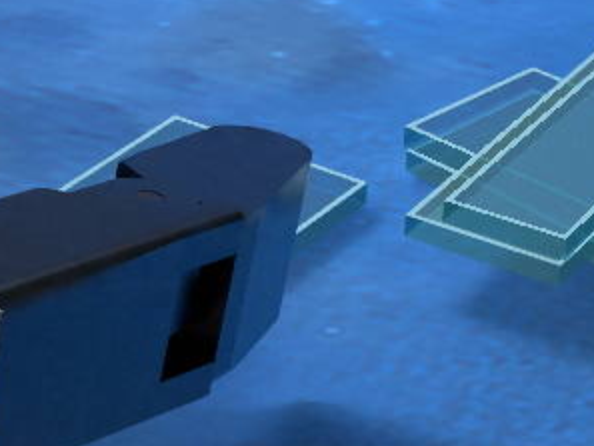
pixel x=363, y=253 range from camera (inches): 29
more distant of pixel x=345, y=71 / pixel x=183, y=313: pixel x=345, y=71
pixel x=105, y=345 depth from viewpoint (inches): 24
